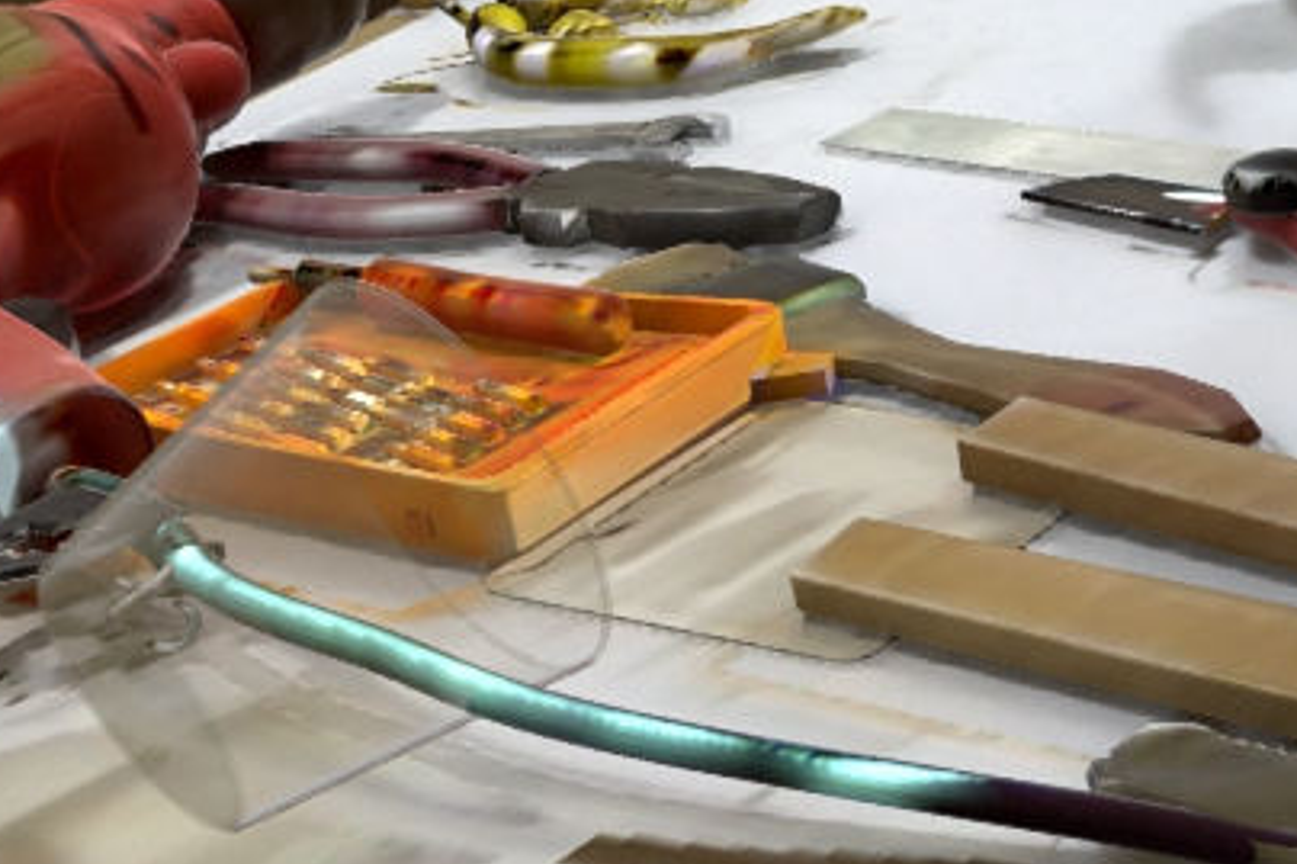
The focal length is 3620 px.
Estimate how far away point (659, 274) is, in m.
0.794
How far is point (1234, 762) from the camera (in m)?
0.557
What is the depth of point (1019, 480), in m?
0.669
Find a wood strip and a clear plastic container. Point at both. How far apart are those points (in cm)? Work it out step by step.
Wood strip: at (1192, 640), depth ≈ 59.1 cm
Clear plastic container: at (306, 483), depth ≈ 57.9 cm
Difference in the image plane ≈ 14.5 cm
Depth difference = 59.1 - 57.9 = 1.2 cm
Straight-line distance = √(difference in the image plane² + depth difference²) = √(14.5² + 1.2²) = 14.5 cm
